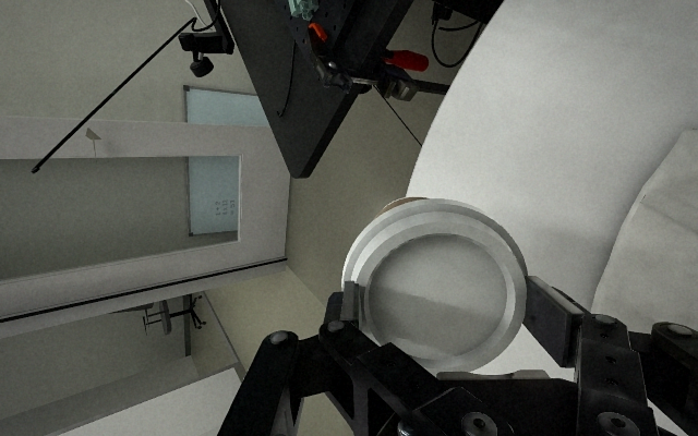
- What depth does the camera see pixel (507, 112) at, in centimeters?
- It's about 30.1 centimeters away.
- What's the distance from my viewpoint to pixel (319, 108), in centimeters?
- Approximately 45.1 centimeters.
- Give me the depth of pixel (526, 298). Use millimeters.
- About 148 millimeters.
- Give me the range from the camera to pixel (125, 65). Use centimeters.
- I'd estimate 160.7 centimeters.
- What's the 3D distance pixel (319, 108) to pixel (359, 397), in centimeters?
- Around 41.0 centimeters, point to point.
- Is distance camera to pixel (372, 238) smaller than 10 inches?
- yep
